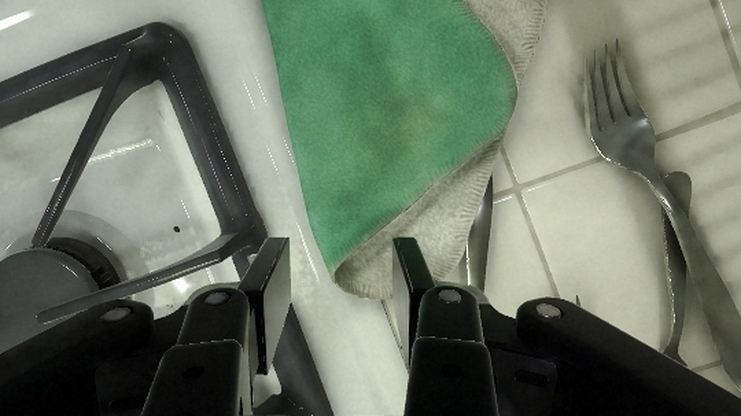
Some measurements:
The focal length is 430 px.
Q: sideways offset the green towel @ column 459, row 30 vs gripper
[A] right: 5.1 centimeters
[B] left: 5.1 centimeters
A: [A] right: 5.1 centimeters
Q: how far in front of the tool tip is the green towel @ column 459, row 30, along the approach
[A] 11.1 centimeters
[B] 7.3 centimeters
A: [B] 7.3 centimeters
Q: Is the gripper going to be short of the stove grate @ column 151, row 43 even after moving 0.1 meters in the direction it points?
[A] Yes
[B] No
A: [B] No
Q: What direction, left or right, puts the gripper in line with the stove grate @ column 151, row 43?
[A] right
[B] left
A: [B] left
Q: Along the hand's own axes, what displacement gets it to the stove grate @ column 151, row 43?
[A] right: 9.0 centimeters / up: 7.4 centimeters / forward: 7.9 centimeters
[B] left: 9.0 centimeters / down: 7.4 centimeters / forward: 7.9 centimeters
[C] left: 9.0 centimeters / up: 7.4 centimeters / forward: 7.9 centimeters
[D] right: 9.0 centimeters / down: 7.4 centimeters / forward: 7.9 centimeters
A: [C] left: 9.0 centimeters / up: 7.4 centimeters / forward: 7.9 centimeters
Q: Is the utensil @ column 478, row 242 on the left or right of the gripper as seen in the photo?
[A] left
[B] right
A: [B] right
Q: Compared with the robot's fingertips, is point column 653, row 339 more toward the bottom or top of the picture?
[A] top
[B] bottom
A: [B] bottom
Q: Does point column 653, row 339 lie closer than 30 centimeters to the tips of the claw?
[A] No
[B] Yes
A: [B] Yes
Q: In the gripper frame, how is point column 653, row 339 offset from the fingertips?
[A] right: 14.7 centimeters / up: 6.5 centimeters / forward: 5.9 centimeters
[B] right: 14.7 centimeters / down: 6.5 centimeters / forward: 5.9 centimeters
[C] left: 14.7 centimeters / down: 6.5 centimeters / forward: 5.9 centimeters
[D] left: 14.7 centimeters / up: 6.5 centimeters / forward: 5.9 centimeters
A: [B] right: 14.7 centimeters / down: 6.5 centimeters / forward: 5.9 centimeters
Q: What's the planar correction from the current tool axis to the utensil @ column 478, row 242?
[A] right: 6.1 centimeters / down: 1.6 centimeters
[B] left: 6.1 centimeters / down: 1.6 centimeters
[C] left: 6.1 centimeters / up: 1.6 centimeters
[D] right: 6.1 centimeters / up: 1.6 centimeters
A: [A] right: 6.1 centimeters / down: 1.6 centimeters
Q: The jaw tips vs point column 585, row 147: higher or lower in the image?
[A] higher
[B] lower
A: [B] lower
